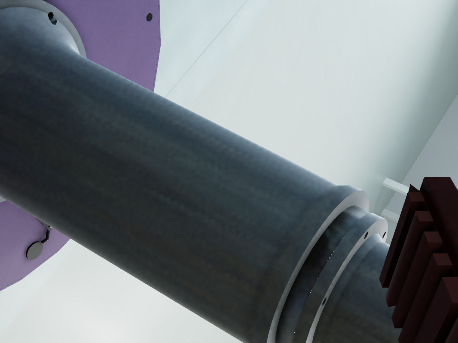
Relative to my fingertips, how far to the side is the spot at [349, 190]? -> 13.5 centimetres to the right
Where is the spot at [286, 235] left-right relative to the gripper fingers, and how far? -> 8.2 centimetres to the right
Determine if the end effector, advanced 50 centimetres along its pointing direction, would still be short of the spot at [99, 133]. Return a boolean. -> False
